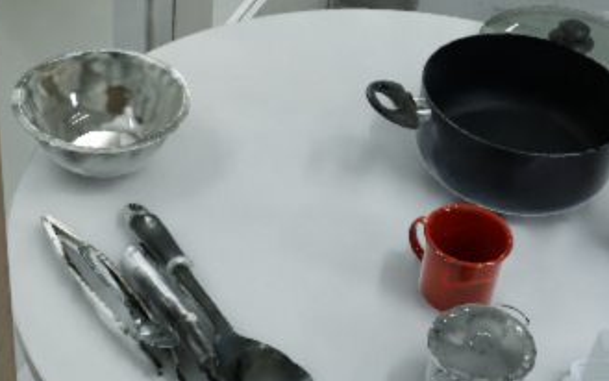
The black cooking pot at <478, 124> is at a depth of 148 cm.
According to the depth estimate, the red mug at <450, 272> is 119 cm from the camera.
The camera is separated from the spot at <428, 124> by 134 cm.
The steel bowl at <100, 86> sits 141 cm from the camera.
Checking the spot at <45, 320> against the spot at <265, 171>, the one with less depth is the spot at <45, 320>.
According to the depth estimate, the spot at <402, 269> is 127 cm from the camera.
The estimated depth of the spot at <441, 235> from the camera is 125 cm.
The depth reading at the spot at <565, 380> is 114 cm.
